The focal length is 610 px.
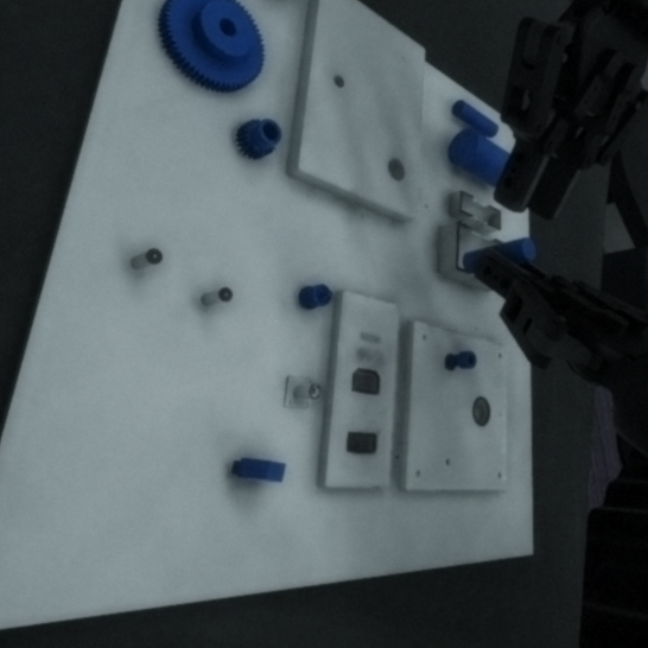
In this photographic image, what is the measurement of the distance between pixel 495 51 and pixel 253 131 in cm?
34.0

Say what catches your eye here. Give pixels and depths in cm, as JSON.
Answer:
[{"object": "large blue gear", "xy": [209, 35], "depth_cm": 33.4}, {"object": "large blue cylinder", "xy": [467, 145], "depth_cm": 47.0}]

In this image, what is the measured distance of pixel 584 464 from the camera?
57.3cm

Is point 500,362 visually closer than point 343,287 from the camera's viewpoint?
No

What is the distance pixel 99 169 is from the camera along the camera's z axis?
31.5 cm

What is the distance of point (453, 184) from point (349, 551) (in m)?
0.282

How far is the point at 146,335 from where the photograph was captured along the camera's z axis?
1.060ft

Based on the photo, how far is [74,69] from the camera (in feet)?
1.041

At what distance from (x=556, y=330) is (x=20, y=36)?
0.296 metres

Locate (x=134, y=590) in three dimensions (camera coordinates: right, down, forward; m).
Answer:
(-0.079, 0.115, 0.312)

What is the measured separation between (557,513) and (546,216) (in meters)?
0.296

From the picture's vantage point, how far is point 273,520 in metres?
0.357

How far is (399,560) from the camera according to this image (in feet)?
1.342

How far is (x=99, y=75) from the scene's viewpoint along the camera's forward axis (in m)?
0.322

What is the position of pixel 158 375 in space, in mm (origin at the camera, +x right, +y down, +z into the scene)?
(-77, 22, 325)

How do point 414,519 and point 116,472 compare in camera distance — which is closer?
point 116,472

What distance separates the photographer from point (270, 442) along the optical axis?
1.181 ft

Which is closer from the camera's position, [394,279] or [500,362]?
[394,279]
